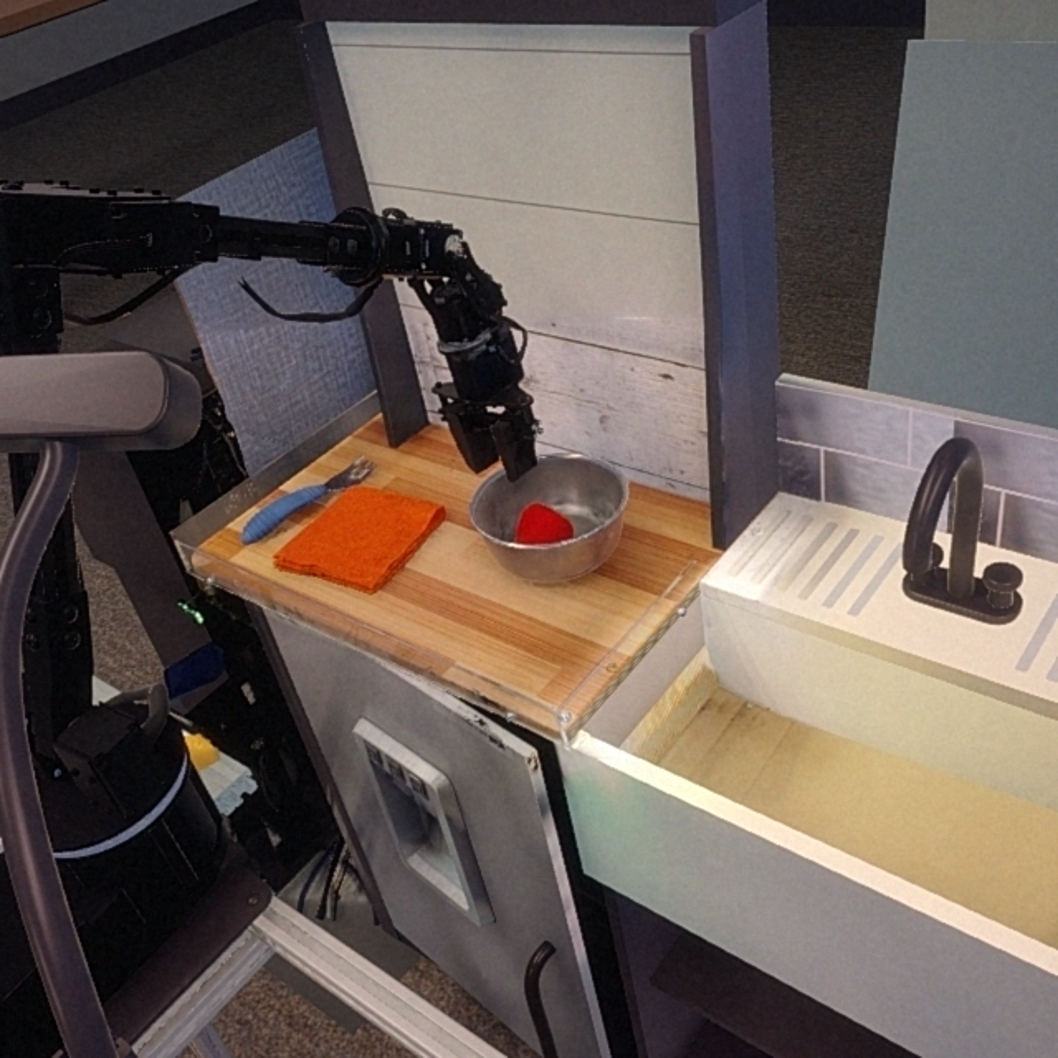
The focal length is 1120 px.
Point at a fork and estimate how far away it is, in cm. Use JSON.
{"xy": [273, 513], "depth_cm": 91.6}
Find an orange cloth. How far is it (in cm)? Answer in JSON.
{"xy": [349, 536], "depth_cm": 88.6}
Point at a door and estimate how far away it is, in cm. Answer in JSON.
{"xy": [447, 764], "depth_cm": 80.5}
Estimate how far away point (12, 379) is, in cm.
35.9
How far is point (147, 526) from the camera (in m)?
1.147
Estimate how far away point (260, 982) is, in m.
1.193
